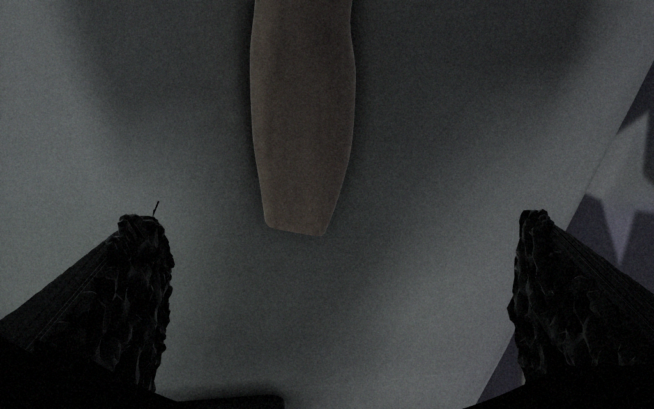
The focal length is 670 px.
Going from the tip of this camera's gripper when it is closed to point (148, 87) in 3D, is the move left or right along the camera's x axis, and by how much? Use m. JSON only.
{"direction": "left", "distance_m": 0.042}

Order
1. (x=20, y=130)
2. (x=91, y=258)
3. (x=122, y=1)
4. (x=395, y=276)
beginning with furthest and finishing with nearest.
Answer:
(x=395, y=276), (x=20, y=130), (x=122, y=1), (x=91, y=258)

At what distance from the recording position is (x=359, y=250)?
0.687 feet

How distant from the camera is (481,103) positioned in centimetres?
16.9

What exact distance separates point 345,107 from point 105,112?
0.184 ft

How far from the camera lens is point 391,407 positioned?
302 millimetres

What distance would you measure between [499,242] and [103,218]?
0.398 ft

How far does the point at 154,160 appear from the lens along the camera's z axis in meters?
0.17

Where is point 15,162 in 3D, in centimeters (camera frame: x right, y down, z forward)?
(-7.6, -1.0, 16.3)

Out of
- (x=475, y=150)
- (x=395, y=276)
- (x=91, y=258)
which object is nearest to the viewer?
(x=91, y=258)

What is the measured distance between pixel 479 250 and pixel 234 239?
8.0 cm

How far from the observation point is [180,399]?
0.881ft

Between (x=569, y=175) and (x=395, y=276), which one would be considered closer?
(x=569, y=175)

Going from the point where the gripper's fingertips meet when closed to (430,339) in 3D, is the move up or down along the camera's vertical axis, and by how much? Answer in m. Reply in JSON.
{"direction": "down", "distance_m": 0.045}

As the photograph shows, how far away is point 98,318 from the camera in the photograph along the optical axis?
0.08 m

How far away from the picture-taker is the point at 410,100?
0.17 metres

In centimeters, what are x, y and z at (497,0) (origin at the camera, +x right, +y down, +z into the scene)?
(3.7, -4.5, 14.7)

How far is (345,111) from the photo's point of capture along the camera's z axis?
0.15m

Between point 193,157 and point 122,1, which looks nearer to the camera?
point 122,1

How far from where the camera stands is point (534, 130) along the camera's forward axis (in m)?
0.18

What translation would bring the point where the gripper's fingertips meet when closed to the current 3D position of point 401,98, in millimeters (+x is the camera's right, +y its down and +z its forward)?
(16, -33, 51)

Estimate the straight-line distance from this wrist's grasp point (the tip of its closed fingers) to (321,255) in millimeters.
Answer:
96

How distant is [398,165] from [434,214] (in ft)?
0.09

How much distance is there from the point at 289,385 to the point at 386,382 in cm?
4.2

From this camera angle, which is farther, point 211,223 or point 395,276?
point 395,276

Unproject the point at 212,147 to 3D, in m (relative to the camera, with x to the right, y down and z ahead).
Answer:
(-0.029, -0.014, 0.168)

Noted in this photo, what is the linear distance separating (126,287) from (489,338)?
0.658 feet
